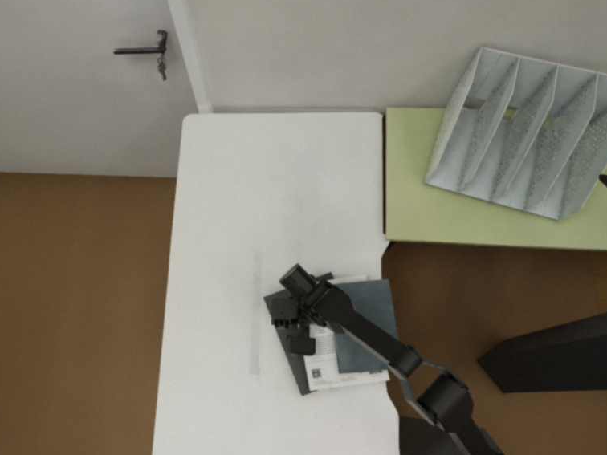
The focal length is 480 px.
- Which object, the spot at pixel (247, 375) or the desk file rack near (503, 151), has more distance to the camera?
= desk file rack near (503, 151)
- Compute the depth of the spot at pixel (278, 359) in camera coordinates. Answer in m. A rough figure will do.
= 1.2
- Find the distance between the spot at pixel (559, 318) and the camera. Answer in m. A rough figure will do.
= 2.0
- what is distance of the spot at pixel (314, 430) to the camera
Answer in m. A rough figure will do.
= 1.2
